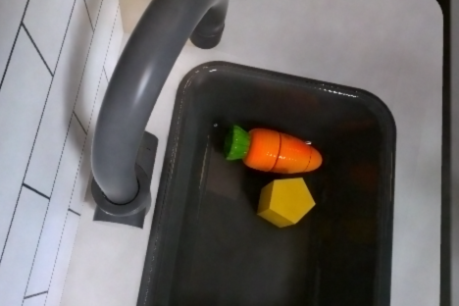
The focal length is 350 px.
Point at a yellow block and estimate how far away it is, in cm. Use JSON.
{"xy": [296, 198], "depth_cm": 29.2}
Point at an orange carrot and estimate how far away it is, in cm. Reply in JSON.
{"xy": [266, 142], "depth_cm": 30.1}
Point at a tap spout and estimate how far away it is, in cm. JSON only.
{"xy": [165, 21], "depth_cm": 13.0}
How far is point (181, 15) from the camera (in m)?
0.133
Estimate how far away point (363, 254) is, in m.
0.276
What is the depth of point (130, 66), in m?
0.130
